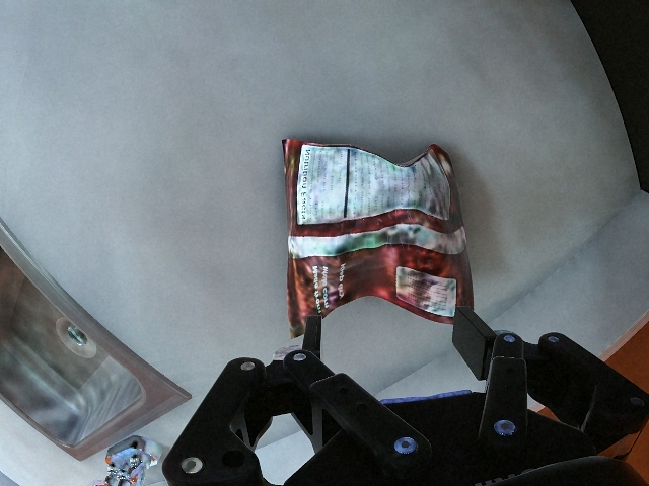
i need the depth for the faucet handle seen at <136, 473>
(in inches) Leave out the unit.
12.2
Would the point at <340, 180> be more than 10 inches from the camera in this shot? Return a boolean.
false
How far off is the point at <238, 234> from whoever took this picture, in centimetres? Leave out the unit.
24.0
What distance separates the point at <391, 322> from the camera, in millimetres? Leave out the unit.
279
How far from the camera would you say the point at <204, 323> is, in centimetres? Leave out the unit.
27.6
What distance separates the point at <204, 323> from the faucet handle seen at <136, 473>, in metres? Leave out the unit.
0.274
